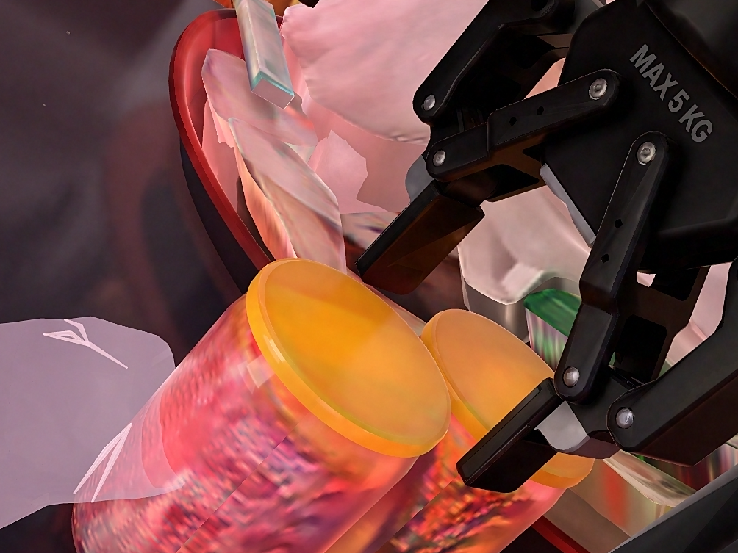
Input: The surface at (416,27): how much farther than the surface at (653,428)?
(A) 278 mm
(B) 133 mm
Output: (A)
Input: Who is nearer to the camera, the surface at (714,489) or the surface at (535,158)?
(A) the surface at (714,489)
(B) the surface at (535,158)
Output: (A)
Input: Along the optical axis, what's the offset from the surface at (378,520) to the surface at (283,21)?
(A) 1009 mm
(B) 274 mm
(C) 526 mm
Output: (B)
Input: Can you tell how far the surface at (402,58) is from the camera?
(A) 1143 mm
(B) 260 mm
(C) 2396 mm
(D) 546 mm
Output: (D)
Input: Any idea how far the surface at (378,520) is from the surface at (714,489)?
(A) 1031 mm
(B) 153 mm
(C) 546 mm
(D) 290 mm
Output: (D)
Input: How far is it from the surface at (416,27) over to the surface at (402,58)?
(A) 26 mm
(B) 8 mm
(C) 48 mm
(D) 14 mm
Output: (A)
